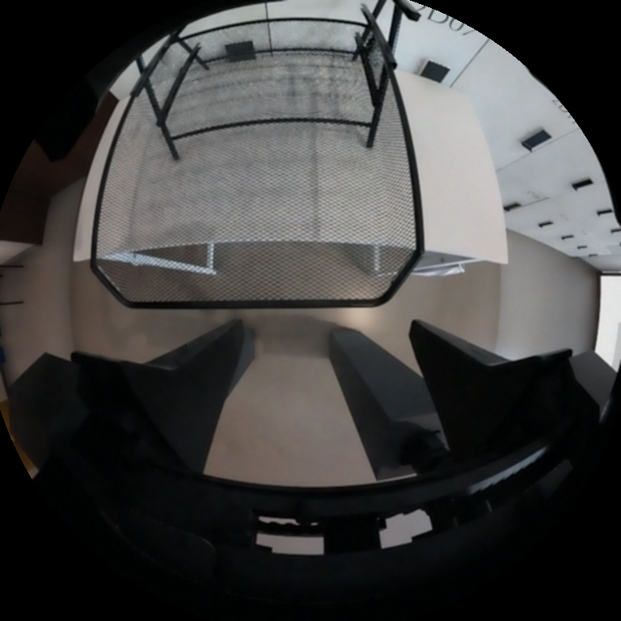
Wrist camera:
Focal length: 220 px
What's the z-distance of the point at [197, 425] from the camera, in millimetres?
65 millimetres
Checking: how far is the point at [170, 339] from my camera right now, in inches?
40.3 inches
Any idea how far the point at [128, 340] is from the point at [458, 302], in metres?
1.901 metres
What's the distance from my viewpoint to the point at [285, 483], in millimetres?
1129 millimetres
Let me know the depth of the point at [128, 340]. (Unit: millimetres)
1013 millimetres
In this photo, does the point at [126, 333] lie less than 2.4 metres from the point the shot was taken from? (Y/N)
Y
